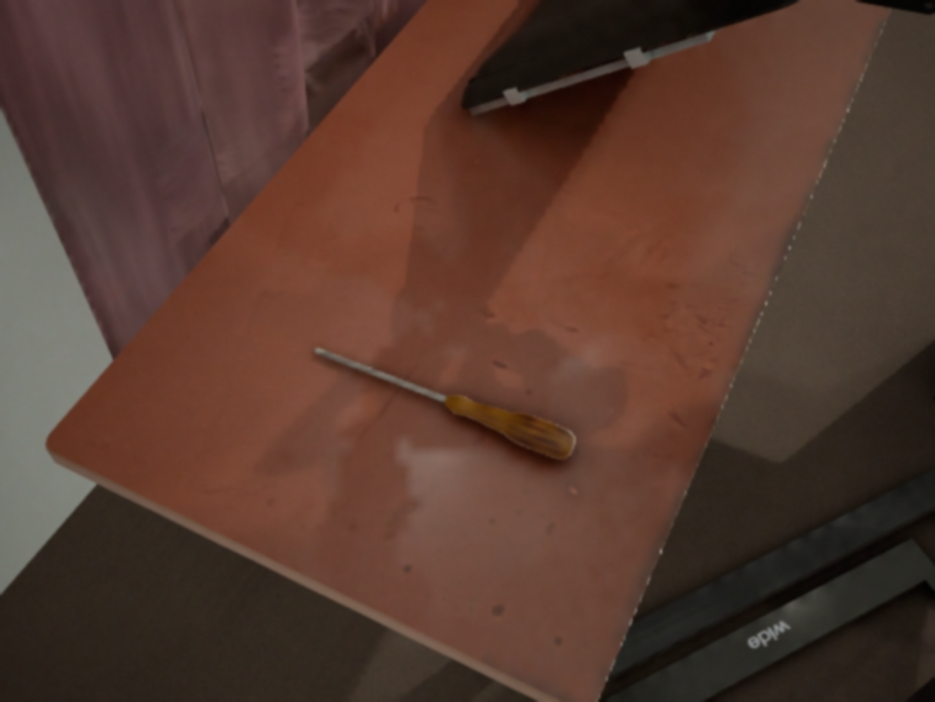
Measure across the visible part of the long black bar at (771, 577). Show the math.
Actual span ≈ 4.2 cm
Opposite edges: (761, 558), (779, 592)
Span in the image = √((779 − 761)² + (592 − 558)²) = 38 px
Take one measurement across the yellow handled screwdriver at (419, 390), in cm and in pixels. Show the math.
Actual span ≈ 21.8 cm
Opposite edges: (312, 350), (573, 448)
Span in the image = √((573 − 312)² + (448 − 350)²) = 279 px
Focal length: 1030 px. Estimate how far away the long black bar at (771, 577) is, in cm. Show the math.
Distance from the camera = focal length × actual span ÷ span in the image = 1030 × 4.2 ÷ 38 = 113.8 cm
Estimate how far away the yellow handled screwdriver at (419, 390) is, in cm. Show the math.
Distance from the camera = focal length × actual span ÷ span in the image = 1030 × 21.8 ÷ 279 = 80.5 cm
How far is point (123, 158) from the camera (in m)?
0.861
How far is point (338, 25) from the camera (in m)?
1.050
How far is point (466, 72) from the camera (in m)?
1.010
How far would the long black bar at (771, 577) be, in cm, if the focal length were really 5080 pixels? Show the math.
Distance from the camera = focal length × actual span ÷ span in the image = 5080 × 4.2 ÷ 38 = 561.5 cm
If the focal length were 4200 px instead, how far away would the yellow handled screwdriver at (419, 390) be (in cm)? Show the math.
Distance from the camera = focal length × actual span ÷ span in the image = 4200 × 21.8 ÷ 279 = 328.2 cm
